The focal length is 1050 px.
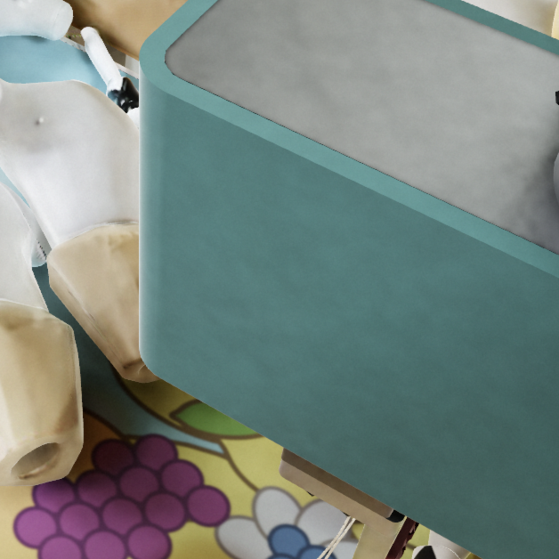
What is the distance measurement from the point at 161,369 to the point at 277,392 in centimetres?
2.7

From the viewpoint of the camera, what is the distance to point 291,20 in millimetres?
158

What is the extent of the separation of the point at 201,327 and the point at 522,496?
5.9cm

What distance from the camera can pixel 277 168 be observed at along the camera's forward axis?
14.4 centimetres

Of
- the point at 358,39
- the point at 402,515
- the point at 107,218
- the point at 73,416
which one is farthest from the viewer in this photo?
the point at 107,218

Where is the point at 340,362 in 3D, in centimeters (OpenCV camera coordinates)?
(1.0, 1.3, 16.8)

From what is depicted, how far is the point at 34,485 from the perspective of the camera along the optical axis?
0.31 m

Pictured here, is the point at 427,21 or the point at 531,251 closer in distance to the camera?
the point at 531,251

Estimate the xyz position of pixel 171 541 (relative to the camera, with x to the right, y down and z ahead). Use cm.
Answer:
(-3.1, 7.6, 30.2)

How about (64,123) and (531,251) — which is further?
(64,123)

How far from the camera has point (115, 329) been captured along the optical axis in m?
0.31

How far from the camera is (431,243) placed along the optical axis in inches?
5.49

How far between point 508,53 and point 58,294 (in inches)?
7.82

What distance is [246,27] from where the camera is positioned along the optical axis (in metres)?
0.16

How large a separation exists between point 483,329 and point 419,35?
47mm

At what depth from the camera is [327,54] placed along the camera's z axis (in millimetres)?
154

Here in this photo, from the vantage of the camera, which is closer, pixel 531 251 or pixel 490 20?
pixel 531 251

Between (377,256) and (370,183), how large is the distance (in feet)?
0.04

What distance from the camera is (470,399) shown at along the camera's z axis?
158 mm

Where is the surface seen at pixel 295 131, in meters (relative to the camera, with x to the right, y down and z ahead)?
(0.002, -0.020, 0.143)

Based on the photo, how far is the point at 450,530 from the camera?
185 millimetres

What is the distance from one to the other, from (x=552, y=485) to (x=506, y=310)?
3.6 centimetres

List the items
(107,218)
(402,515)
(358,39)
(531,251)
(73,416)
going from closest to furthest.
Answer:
(531,251) → (358,39) → (402,515) → (73,416) → (107,218)
